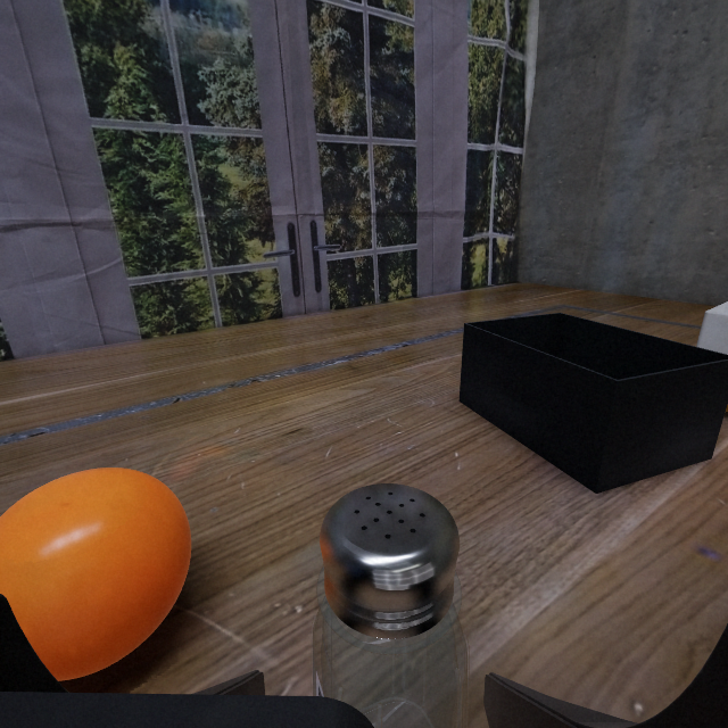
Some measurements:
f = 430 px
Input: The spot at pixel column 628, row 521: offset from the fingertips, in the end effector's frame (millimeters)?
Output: right: 149 millimetres, then down: 21 millimetres, then forward: 121 millimetres
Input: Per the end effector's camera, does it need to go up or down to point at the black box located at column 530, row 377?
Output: up
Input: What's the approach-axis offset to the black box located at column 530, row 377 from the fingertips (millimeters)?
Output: 204 millimetres
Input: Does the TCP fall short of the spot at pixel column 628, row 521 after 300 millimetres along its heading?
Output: no
